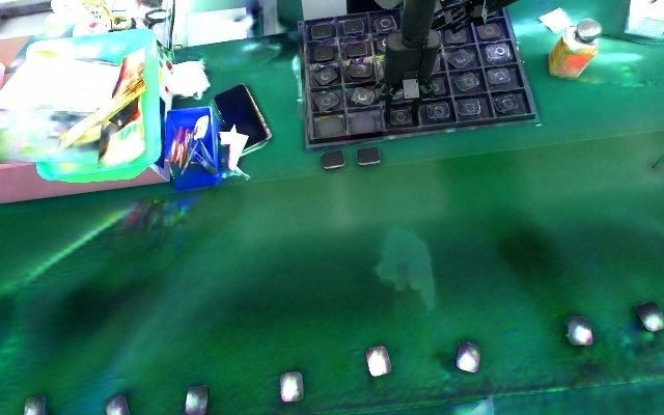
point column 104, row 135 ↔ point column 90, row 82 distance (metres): 0.113
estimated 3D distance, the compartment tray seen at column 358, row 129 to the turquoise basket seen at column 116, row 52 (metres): 0.497
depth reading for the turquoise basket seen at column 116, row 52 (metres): 0.754
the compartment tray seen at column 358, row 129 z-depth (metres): 0.845
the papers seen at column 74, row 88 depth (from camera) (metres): 0.713
